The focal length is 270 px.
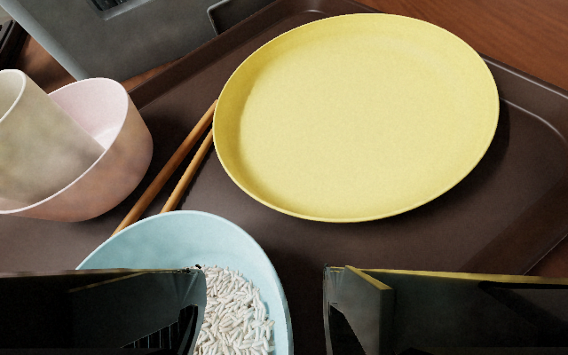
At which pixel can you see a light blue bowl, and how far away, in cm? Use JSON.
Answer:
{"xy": [184, 245], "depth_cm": 15.6}

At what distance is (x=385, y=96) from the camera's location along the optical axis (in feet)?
0.659

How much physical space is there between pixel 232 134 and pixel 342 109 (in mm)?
86

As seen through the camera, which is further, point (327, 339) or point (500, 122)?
point (500, 122)

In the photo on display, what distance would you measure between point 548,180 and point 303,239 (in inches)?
5.51

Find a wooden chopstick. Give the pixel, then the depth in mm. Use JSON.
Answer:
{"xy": [142, 207], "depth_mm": 197}

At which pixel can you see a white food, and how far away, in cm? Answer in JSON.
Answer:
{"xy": [238, 334], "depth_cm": 13.3}

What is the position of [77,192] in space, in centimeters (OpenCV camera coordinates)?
(-12.9, 0.9, 16.8)

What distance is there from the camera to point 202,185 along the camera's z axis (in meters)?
0.201

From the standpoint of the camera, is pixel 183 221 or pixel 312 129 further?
pixel 312 129

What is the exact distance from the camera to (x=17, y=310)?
0.029m

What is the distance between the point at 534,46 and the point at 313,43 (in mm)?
168

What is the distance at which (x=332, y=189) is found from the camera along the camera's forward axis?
0.172 metres

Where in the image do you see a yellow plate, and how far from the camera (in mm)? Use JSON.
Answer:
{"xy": [397, 143], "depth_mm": 179}

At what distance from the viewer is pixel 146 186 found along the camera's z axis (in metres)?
0.213

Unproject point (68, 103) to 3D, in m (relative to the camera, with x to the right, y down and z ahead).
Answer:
(-0.186, -0.064, 0.232)

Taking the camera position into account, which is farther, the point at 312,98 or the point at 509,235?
the point at 312,98

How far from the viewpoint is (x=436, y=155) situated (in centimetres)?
16.8

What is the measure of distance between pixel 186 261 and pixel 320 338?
3.51 inches

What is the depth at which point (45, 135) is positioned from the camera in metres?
0.159

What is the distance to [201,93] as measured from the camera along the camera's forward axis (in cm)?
25.7
